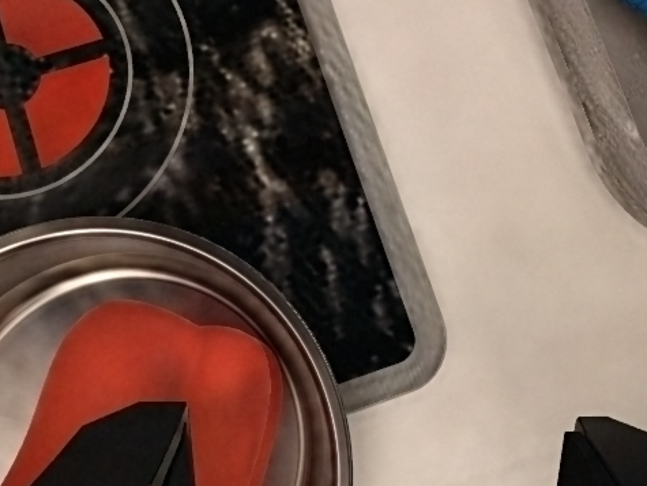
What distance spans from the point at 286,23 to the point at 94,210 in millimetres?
66

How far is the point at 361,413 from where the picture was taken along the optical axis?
6.44 inches

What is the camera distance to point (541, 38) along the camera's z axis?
0.572 ft

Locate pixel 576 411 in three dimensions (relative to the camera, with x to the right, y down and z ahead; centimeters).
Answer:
(6.1, 4.1, 16.4)

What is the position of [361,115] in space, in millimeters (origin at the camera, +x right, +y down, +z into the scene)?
(9, -32, 167)

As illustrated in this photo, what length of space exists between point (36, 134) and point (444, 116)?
101mm

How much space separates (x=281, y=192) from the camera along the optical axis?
0.165 metres

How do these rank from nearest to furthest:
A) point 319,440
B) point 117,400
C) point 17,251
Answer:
point 117,400 < point 17,251 < point 319,440

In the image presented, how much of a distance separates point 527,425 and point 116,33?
13.9 centimetres

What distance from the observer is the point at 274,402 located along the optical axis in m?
0.133

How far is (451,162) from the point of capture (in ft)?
0.559

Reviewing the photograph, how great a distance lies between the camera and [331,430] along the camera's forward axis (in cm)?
13.1

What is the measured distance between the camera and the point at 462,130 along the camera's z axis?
171 millimetres

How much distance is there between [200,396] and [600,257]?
0.106 m

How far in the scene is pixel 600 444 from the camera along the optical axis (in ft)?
0.270

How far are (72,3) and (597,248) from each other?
145 mm

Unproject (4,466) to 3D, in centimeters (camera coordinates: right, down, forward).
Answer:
(-7.1, 5.0, 15.6)

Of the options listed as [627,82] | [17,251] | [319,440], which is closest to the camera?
[17,251]

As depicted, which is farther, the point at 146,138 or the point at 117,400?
the point at 146,138

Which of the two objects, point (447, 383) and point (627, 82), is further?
point (627, 82)

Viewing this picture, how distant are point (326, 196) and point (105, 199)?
53 mm

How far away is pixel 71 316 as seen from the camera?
160mm

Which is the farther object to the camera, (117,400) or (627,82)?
(627,82)
